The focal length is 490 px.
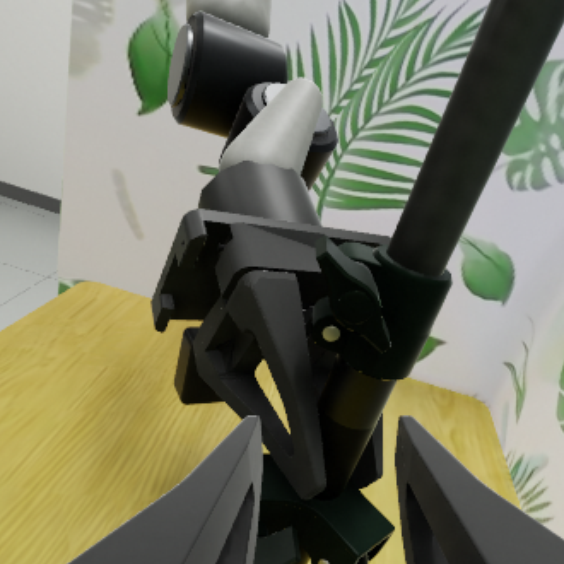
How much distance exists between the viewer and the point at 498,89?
0.392 ft

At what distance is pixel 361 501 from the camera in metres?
0.18

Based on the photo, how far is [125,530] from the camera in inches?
2.43

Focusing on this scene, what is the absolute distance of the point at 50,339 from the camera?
22.04 inches

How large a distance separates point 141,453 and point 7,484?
103 millimetres

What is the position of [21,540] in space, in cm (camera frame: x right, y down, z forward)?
(-18.2, 18.6, 34.1)

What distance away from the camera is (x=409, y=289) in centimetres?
13.8

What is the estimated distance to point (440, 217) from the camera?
0.13 m

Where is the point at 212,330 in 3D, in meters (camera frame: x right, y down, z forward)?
(-0.027, 0.022, 0.198)

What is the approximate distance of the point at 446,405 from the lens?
642mm

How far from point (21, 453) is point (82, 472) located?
53 millimetres

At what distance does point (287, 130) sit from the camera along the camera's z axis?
0.24m

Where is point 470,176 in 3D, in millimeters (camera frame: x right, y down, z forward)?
(51, -26, 128)

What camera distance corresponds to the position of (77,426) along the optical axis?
0.45 meters
